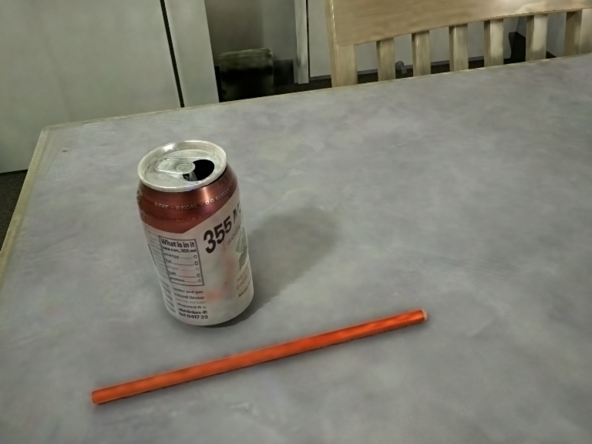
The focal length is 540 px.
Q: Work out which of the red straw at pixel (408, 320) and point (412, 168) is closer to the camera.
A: the red straw at pixel (408, 320)
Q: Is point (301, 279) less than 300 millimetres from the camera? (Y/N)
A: N
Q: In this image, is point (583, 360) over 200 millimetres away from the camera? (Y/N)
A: Y
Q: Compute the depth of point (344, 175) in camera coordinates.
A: 536 millimetres
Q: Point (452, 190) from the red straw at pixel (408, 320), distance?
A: 176 millimetres
